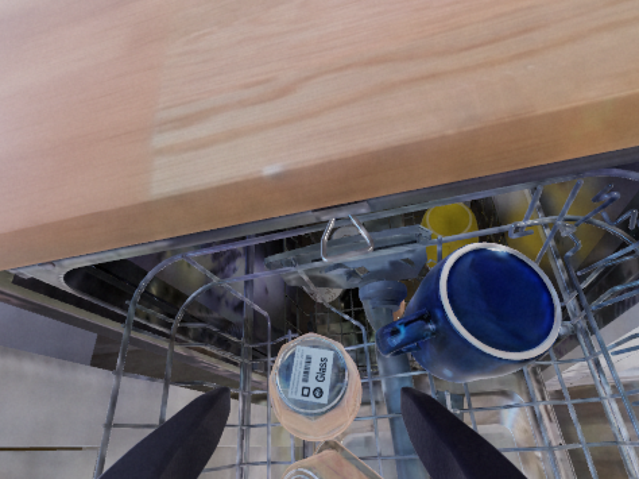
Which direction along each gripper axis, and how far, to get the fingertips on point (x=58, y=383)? Measured from the fingertips in the tool frame, point (x=58, y=383) lies 20.3 cm left, 4.8 cm down and 11.4 cm forward.
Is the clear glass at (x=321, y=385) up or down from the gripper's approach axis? For pointing at the clear glass at (x=321, y=385), the required vertical shift in gripper coordinates is down.
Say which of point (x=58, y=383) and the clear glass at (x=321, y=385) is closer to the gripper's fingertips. Of point (x=58, y=383) and the clear glass at (x=321, y=385), the one closer to the gripper's fingertips is the clear glass at (x=321, y=385).
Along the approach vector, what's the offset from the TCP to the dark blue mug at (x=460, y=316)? For the fingertips to be even with the dark blue mug at (x=460, y=316), the arm must advance 7.2 cm.
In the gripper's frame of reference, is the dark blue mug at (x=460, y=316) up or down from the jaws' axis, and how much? In the wrist camera image, the vertical offset of the dark blue mug at (x=460, y=316) from the gripper's pointing line is 1.8 cm up.
